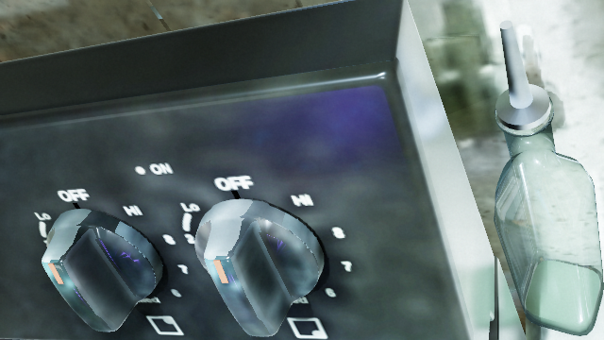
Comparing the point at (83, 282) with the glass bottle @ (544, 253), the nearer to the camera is the point at (83, 282).
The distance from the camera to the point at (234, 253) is 0.231 m.
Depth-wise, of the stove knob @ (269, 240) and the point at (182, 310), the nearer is the stove knob @ (269, 240).
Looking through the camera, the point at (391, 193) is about 0.228 m away.
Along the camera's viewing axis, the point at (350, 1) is 0.224 m out.
